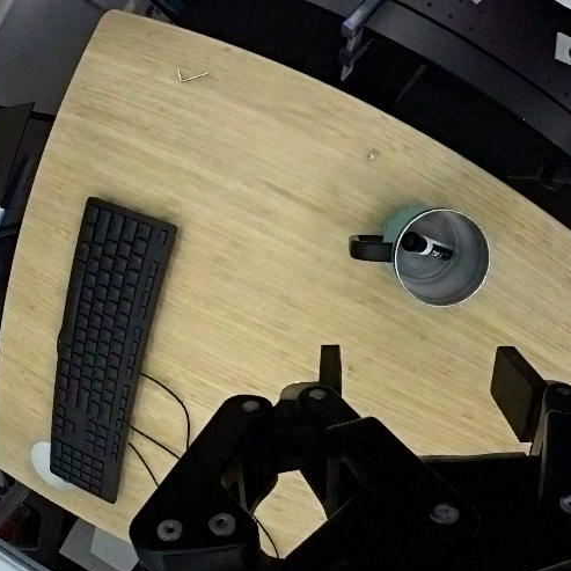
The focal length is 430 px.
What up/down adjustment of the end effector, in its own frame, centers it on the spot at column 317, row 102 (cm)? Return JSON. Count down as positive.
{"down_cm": -15.6}
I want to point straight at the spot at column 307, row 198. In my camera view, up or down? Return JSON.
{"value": "up"}
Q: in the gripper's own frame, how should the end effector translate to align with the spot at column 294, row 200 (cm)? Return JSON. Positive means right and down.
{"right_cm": -8.1, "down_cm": -4.4}
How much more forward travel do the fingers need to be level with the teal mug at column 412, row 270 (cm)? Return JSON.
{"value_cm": 31.8}
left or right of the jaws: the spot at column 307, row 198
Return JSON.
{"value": "left"}
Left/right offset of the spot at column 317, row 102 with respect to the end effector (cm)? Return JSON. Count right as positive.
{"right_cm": -5.6}
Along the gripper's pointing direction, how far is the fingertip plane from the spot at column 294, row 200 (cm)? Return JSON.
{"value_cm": 33.0}
